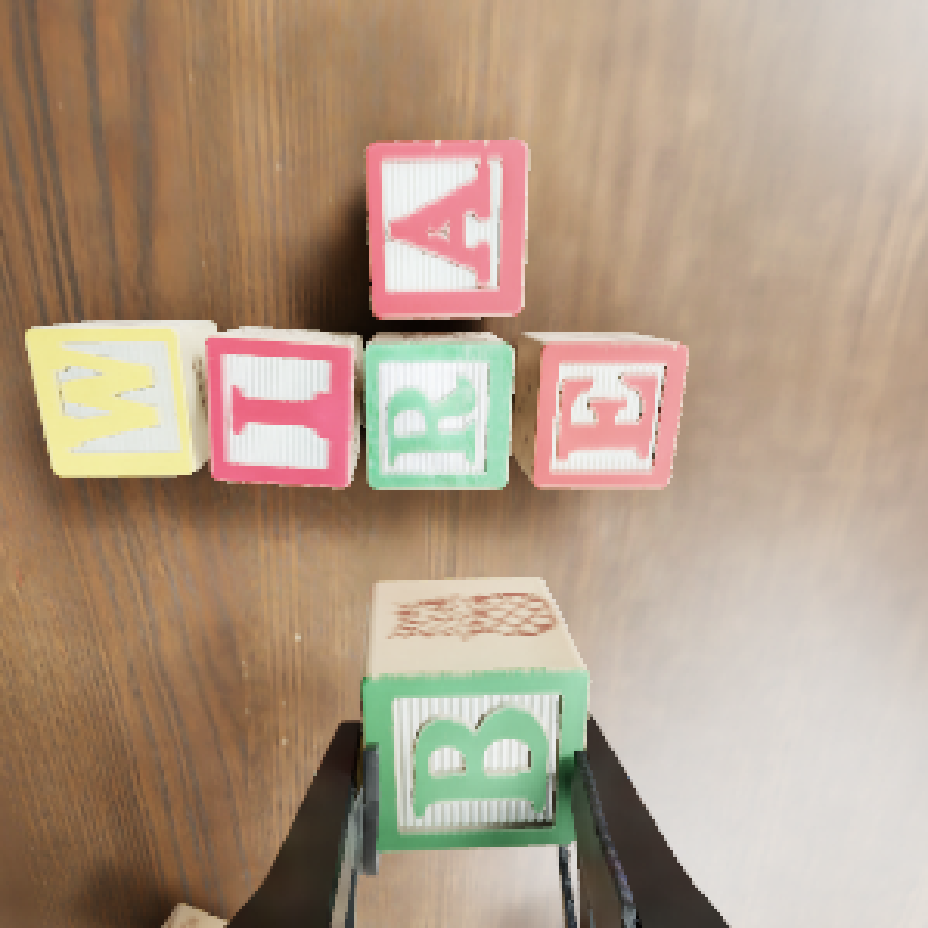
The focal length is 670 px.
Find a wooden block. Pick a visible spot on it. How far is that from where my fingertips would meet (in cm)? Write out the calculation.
Where the fingertips would meet: at (461, 756), depth ≈ 10.7 cm
Wooden block: at (271, 420), depth ≈ 13.7 cm
Forward = object depth − fingertip depth = 13.7 − 10.7 = 3.0 cm
Right of the fingertips ≈ -3.7 cm
Down from the fingertips ≈ -5.8 cm
Total distance = √(forward² + right² + down²) = √(3.0² + (-3.7)² + (-5.8)²) = 7.5 cm
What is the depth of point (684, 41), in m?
0.140
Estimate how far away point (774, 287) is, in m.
0.158
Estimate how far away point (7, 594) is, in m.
0.182
